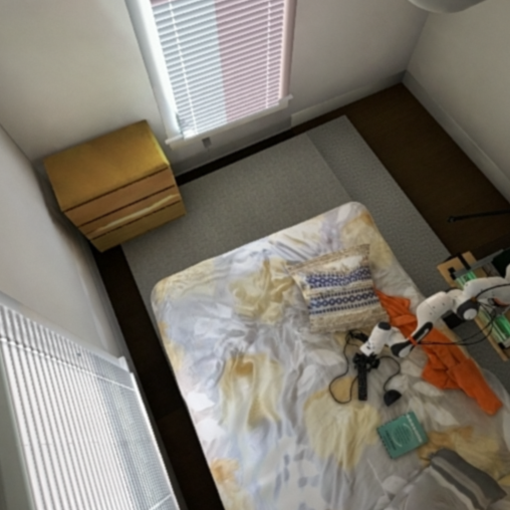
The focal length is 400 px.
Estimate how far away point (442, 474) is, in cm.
199.4
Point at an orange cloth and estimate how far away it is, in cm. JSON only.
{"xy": [459, 371], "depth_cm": 225.4}
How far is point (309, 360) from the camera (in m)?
2.357
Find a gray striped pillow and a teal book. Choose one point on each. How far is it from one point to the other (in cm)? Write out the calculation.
Gray striped pillow: at (460, 487), depth ≈ 191.6 cm
Teal book: at (401, 428), depth ≈ 218.3 cm
Gap across the image ≈ 25.3 cm
Depth gap = 218.3 − 191.6 = 26.7 cm
Distance = √(gap across the image² + depth gap²) = √(25.3² + 26.7²) = 36.8 cm
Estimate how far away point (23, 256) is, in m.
1.903
